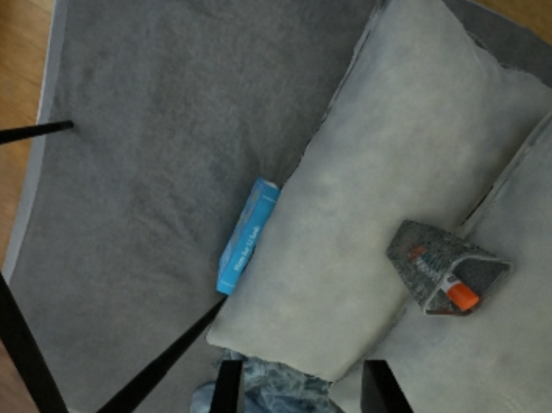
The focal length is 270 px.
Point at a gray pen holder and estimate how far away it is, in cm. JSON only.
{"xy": [459, 257], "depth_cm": 30.2}
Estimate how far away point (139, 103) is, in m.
0.59
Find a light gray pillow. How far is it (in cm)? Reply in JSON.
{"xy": [432, 161], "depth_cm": 37.4}
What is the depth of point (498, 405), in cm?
40.7
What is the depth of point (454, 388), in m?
0.41
